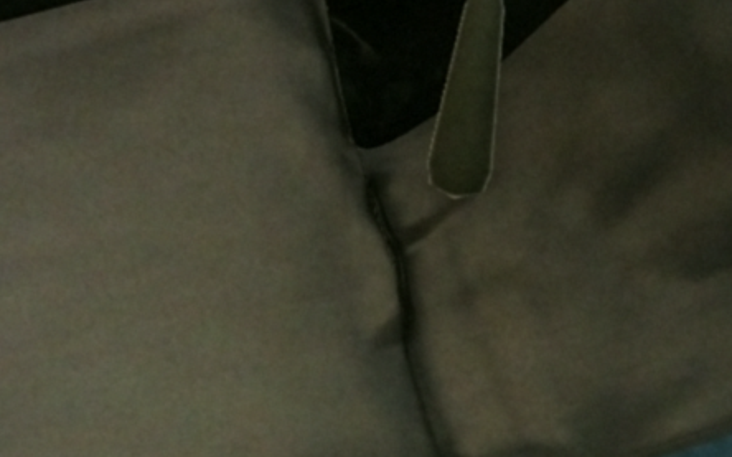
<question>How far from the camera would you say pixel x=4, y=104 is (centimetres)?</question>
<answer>9.9 cm.</answer>
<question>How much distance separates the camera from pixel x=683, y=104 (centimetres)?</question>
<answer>9.1 cm.</answer>
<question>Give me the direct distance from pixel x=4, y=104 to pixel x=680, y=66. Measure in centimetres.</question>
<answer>7.1 cm.</answer>
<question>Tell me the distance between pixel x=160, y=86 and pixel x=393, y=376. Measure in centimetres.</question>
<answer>4.0 cm.</answer>
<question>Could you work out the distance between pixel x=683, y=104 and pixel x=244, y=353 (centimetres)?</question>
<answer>5.5 cm.</answer>
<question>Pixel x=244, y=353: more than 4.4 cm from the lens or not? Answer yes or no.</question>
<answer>Yes.</answer>
